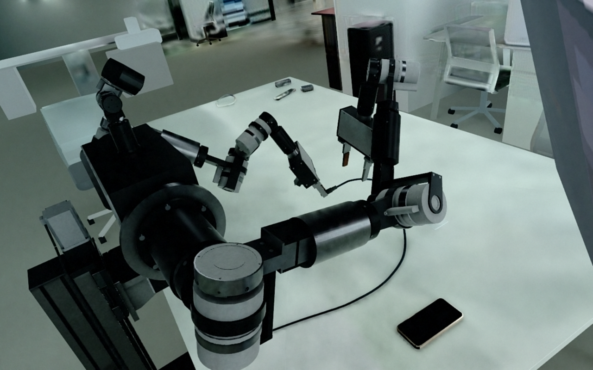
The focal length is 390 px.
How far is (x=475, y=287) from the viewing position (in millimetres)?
999

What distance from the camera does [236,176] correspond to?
1.322 m

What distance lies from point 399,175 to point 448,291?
1.974 feet

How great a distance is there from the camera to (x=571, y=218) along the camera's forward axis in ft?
3.814

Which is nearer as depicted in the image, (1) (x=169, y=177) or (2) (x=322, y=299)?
(1) (x=169, y=177)

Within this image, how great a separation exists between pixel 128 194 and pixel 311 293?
1.879 ft

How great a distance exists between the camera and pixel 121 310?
0.891 meters

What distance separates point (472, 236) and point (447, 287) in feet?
0.755

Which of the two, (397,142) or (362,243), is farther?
(397,142)

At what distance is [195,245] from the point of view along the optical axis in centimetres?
62.2

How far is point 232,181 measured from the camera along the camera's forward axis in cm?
131.6

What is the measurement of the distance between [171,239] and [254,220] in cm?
76.4

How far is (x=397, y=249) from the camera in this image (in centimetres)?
116.7

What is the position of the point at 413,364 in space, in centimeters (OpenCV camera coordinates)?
(25.5, 39.2, 85.0)

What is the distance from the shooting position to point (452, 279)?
1.035m

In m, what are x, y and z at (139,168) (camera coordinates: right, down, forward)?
(-0.311, -0.034, 0.773)

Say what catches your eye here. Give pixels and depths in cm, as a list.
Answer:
- black usb cable (404,236): 118.2 cm
- dark phone (439,313): 93.6 cm

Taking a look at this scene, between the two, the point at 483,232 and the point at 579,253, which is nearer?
the point at 579,253
